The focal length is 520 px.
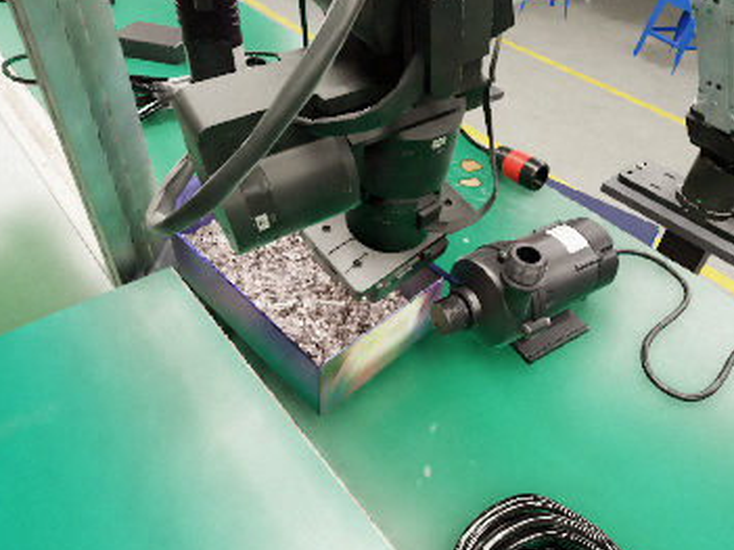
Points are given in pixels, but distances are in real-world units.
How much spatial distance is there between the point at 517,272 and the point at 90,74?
276mm

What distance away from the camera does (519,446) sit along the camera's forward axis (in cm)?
35.8

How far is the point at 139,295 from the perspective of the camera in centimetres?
40.6

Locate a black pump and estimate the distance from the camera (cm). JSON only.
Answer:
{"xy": [532, 268], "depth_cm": 32.1}

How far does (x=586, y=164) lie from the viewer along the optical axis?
6.678ft

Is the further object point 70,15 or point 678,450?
point 678,450

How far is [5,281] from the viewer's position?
46.6 cm

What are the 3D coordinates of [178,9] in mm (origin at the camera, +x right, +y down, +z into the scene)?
(-104, -151, 303)

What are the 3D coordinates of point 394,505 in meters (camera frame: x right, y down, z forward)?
(0.020, 0.138, 0.333)

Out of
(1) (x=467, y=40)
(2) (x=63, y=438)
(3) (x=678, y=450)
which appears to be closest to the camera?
(1) (x=467, y=40)

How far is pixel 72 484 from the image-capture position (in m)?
0.31

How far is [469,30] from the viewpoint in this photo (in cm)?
18.8

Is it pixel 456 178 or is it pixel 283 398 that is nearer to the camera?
pixel 283 398

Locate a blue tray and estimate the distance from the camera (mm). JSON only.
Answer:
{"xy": [352, 360], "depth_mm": 358}

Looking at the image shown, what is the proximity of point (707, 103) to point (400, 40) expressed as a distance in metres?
0.39

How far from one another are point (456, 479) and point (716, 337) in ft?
0.90

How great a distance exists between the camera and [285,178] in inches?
8.69

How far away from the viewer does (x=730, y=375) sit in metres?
0.40

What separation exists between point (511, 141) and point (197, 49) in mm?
2019
